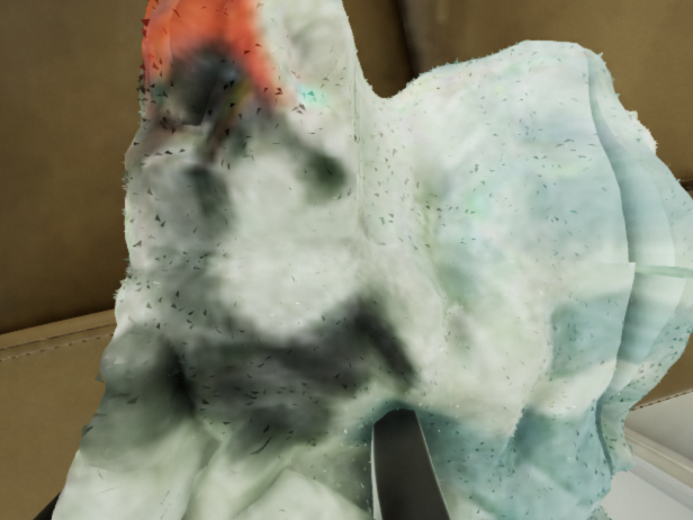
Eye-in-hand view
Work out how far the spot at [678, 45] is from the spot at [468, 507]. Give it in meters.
0.263 m
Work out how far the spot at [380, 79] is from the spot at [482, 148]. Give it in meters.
0.403 m
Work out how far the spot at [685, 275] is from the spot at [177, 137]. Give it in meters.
0.085 m
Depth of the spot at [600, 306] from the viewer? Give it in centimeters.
6.2 cm
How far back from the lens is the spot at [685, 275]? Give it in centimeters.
6.5 cm
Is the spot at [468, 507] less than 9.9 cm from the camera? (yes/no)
yes
